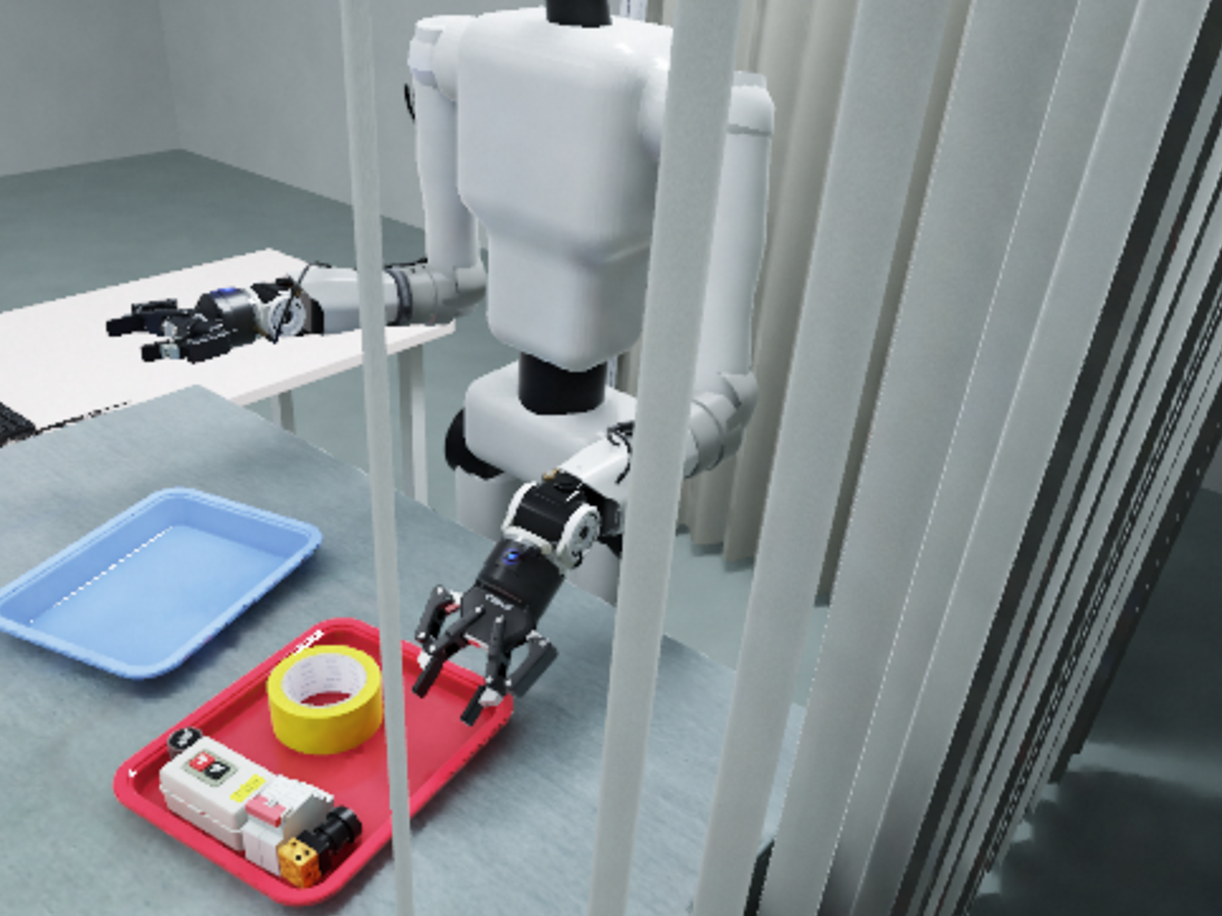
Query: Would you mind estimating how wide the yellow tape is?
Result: 4.3in
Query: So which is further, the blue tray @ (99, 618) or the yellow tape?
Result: the blue tray
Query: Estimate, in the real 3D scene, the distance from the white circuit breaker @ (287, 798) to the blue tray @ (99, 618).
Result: 16.7in
